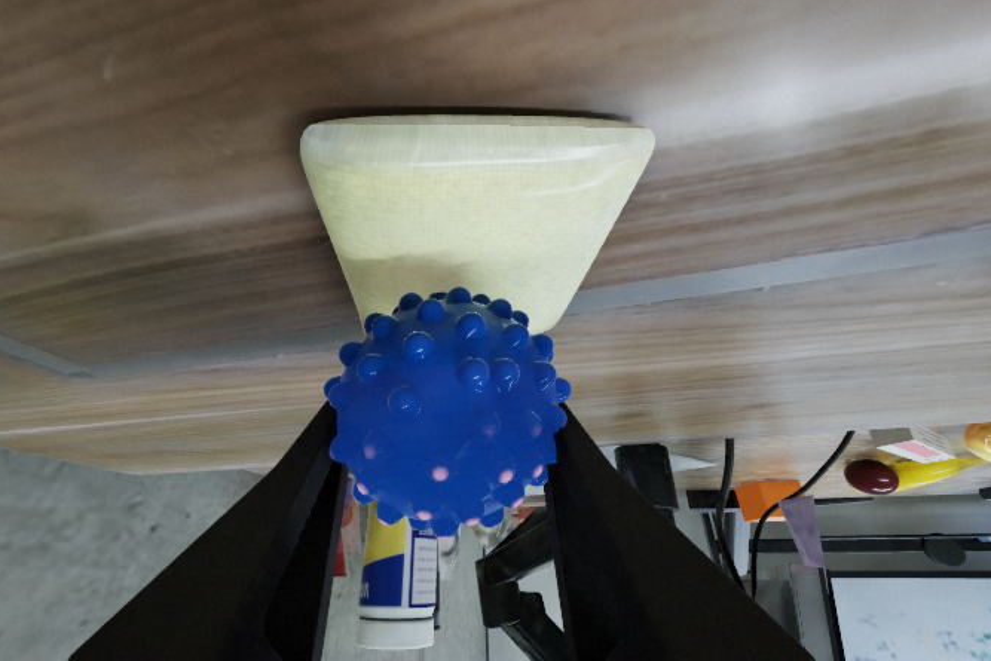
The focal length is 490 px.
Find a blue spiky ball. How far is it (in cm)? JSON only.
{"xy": [467, 409], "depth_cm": 10.1}
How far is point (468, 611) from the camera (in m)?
1.720
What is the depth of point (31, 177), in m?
0.134
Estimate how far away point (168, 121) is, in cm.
11.7
